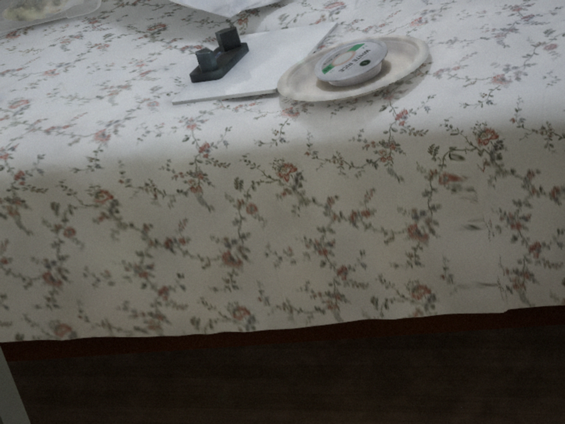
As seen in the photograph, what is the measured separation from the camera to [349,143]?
2661mm

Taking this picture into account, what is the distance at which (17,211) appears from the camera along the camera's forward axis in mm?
2903

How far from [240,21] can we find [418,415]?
0.833 meters

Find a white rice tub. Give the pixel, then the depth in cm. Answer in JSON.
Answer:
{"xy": [348, 58], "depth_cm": 275.4}

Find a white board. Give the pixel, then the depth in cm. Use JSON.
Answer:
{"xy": [234, 71], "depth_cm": 292.2}

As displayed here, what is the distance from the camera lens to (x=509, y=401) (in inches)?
127.29

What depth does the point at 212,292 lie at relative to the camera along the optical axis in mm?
2892

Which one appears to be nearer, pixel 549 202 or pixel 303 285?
pixel 549 202

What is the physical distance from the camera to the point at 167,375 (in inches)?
141.29

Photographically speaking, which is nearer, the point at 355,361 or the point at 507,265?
the point at 507,265

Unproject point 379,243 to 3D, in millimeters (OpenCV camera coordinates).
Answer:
(159, 51, 2746)

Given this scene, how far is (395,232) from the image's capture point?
2727 millimetres

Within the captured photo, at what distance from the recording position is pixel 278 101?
276.5 cm

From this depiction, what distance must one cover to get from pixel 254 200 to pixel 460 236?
13.49 inches

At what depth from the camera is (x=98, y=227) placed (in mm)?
2883

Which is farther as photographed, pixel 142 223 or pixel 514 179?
pixel 142 223

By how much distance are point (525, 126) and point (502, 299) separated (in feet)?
1.060

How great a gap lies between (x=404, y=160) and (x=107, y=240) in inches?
22.23

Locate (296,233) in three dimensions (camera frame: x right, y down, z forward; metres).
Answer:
(0.022, 0.036, 2.781)
